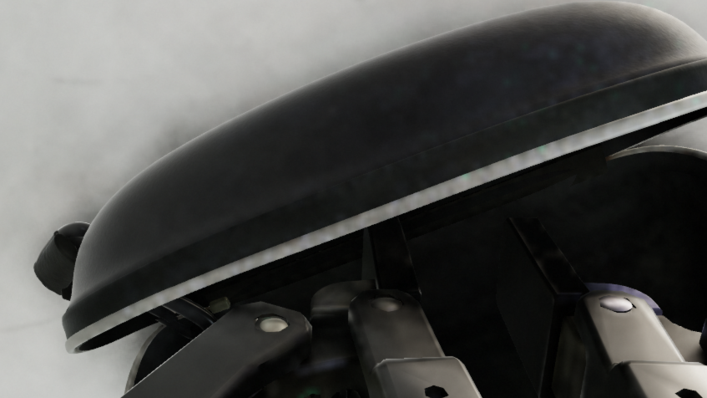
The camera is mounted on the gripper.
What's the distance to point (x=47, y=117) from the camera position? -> 187mm
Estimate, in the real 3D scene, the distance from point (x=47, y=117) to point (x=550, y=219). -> 130mm
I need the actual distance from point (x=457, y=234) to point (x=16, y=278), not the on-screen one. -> 118mm
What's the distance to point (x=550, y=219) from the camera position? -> 201mm
